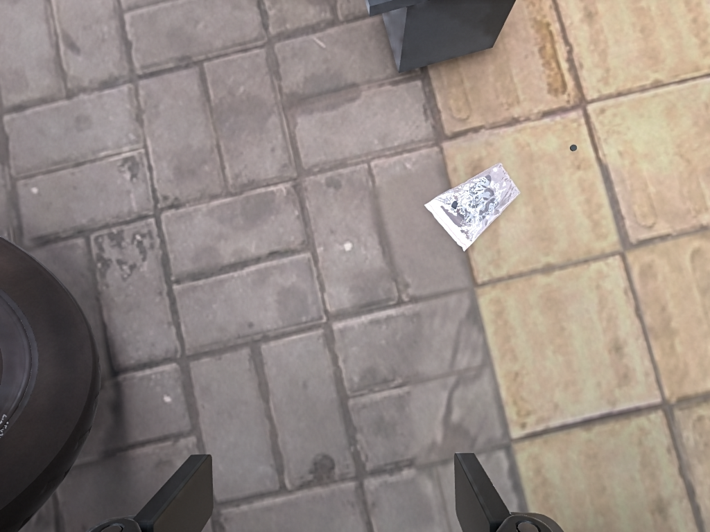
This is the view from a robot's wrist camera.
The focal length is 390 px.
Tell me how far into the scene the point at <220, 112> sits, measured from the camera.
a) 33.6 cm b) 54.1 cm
b
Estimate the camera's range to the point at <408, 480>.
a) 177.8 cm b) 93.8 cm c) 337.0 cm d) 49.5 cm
d
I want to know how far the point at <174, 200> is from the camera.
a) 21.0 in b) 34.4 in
a
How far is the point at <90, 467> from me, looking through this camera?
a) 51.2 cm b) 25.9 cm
a
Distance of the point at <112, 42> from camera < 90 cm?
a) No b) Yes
b
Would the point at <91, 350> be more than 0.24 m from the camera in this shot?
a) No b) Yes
b
